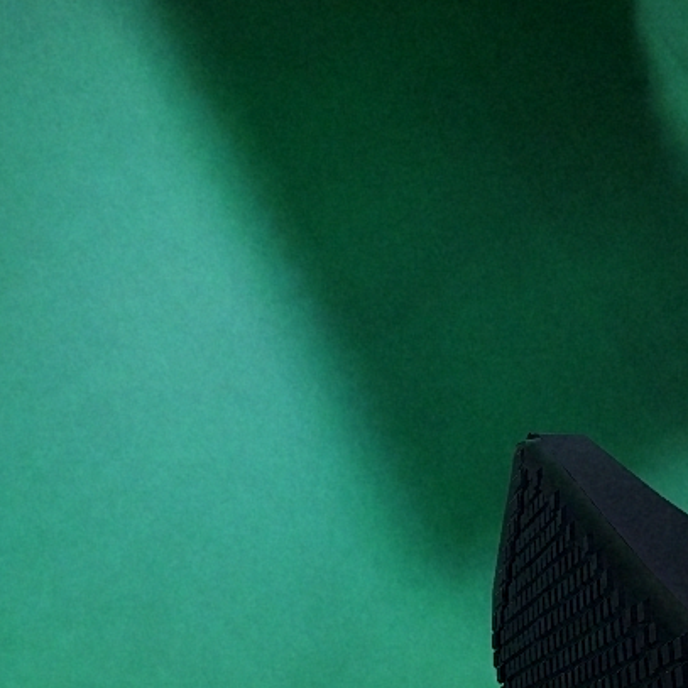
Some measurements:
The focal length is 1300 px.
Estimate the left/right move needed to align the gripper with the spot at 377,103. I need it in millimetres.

38 millimetres right

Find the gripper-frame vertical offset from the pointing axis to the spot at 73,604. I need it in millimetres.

53 millimetres down

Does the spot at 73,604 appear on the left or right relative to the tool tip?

left

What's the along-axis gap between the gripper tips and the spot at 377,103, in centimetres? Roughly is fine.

14 centimetres

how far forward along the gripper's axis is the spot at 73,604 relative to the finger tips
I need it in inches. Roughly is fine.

2 inches

